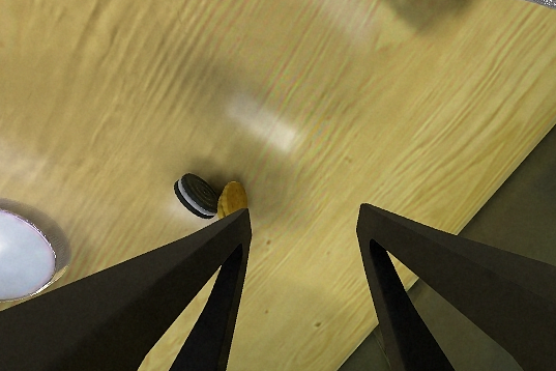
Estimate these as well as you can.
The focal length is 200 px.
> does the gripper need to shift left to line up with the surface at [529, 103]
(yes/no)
no
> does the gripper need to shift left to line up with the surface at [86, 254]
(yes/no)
yes
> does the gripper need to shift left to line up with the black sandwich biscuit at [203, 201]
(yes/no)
yes
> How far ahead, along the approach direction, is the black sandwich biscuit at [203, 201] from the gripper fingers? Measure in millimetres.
59 millimetres
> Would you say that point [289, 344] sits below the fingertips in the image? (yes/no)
yes
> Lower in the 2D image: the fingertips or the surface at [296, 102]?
the fingertips
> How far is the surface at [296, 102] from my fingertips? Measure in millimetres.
130 millimetres
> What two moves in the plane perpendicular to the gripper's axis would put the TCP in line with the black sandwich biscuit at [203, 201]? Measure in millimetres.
72 millimetres to the left and 28 millimetres down
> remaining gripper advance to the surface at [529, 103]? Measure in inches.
7.0 inches
